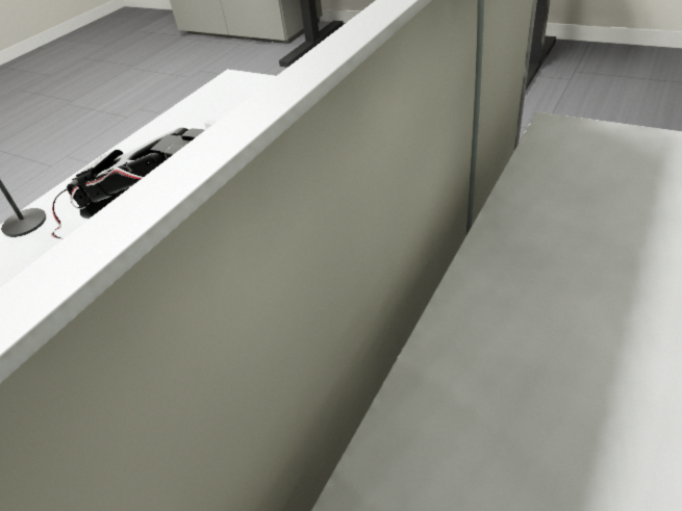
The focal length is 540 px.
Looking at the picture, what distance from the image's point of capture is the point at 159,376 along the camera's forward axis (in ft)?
1.034

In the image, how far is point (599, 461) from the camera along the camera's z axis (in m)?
0.509

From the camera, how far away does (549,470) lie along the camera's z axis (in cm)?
50.7

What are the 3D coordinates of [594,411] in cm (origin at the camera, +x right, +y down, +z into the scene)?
(24.8, 15.3, 54.5)

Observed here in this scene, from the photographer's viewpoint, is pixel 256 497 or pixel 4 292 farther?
pixel 256 497

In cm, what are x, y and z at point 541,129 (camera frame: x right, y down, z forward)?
(34.4, -21.7, 93.3)

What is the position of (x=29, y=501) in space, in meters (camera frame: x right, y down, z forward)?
(-0.149, 0.117, 0.256)

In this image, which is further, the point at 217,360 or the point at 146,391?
the point at 217,360

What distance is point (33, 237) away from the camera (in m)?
0.853

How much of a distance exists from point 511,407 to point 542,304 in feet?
0.491

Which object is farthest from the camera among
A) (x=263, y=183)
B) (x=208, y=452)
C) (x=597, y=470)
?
(x=597, y=470)

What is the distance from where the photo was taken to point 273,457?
0.480 metres

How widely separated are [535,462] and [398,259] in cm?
25.0

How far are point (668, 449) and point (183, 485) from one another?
0.431 metres

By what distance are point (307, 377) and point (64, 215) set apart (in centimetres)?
61.3

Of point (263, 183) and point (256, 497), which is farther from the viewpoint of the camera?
point (256, 497)

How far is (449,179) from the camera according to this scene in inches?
28.85

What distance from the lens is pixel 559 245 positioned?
0.721 meters

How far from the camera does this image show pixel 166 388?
32.3cm

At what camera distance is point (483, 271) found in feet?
2.297

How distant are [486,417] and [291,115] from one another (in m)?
0.367

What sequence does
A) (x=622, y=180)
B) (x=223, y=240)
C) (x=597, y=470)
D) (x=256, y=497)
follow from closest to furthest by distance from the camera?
(x=223, y=240)
(x=256, y=497)
(x=597, y=470)
(x=622, y=180)

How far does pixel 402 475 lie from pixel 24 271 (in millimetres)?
388
